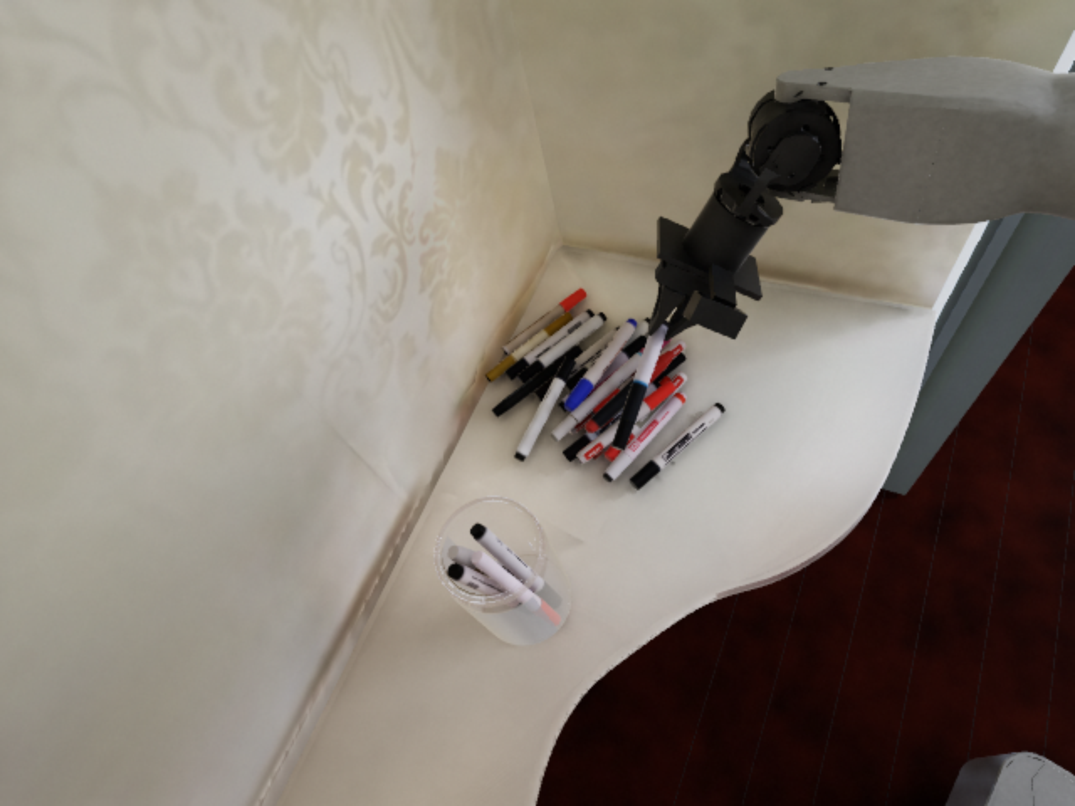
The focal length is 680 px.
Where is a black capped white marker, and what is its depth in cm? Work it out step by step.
Location: (531, 439)
Opposite edges: (518, 460), (560, 379)
Apparent size = √((560 − 518)² + (460 − 379)²) = 91 px
Real size ≈ 11.0 cm
Distance = focal length × real size / apparent size = 680 × 11.0 / 91 = 82.2 cm
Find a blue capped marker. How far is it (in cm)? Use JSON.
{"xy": [598, 371], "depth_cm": 81.2}
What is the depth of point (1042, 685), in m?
1.338
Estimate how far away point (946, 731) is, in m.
1.330
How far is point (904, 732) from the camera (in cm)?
134.1
